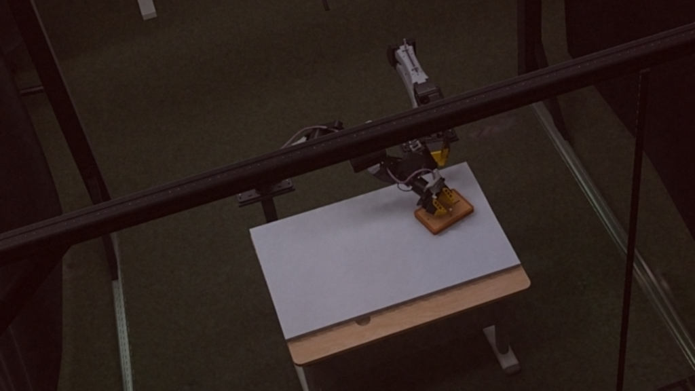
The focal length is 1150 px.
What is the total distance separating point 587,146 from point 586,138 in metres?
0.052

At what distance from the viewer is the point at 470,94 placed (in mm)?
2143

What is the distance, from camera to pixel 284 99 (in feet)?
17.394

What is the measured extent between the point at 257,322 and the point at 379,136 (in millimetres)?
2466

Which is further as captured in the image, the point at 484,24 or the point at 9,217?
the point at 484,24

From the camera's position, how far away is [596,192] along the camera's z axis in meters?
4.625

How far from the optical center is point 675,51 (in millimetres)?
2181

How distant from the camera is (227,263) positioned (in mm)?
4683

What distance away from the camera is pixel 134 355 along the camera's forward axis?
174.47 inches

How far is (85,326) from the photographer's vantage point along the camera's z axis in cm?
455.8

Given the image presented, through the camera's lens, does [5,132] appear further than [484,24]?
No

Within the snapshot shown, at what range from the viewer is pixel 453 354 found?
4.249m

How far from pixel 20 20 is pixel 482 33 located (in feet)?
7.407

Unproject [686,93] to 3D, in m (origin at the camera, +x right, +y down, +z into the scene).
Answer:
(1.139, -0.343, 3.868)

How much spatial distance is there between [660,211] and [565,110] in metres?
0.690

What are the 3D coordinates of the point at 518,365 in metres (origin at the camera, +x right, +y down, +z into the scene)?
(0.614, 0.612, 4.143)

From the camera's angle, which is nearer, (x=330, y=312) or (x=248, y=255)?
(x=330, y=312)

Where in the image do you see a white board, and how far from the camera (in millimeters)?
(331, 255), 3870 millimeters
